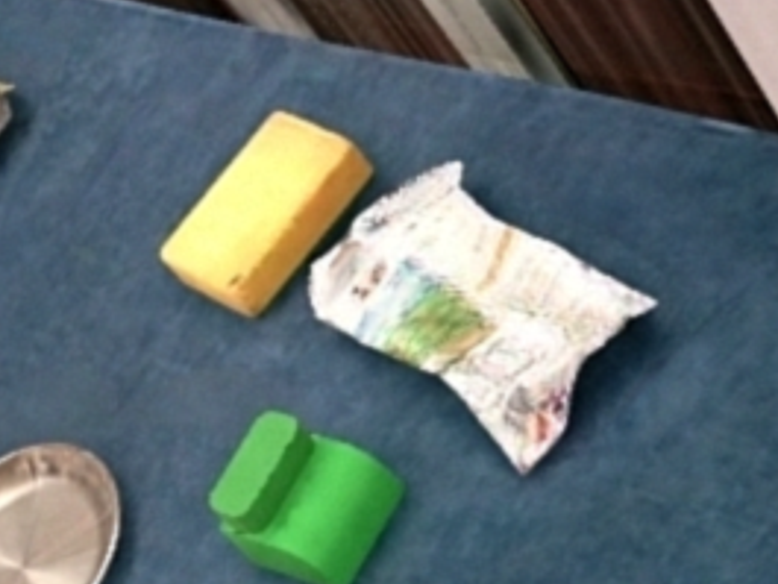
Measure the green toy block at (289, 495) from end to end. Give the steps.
Actual span ≈ 7.9 cm
Edges: (232, 462), (372, 544)
Span in pixels = √((372 − 232)² + (544 − 462)²) = 162 px
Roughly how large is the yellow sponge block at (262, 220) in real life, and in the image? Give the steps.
Actual span ≈ 11.2 cm
Edges: (204, 293), (334, 133)
Span in pixels = √((334 − 204)² + (293 − 133)²) = 206 px
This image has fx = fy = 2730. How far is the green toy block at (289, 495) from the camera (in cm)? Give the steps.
Depth = focal length × actual span ÷ span in pixels = 2730 × 7.9 ÷ 162 = 133.1 cm
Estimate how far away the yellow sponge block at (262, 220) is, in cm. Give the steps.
Depth = focal length × actual span ÷ span in pixels = 2730 × 11.2 ÷ 206 = 148.4 cm
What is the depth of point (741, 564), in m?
1.217
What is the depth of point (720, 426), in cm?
126.7
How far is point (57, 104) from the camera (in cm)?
167.7
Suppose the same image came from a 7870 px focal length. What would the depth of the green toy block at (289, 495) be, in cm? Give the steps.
Depth = focal length × actual span ÷ span in pixels = 7870 × 7.9 ÷ 162 = 383.8 cm
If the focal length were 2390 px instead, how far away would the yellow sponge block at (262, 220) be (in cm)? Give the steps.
Depth = focal length × actual span ÷ span in pixels = 2390 × 11.2 ÷ 206 = 129.9 cm
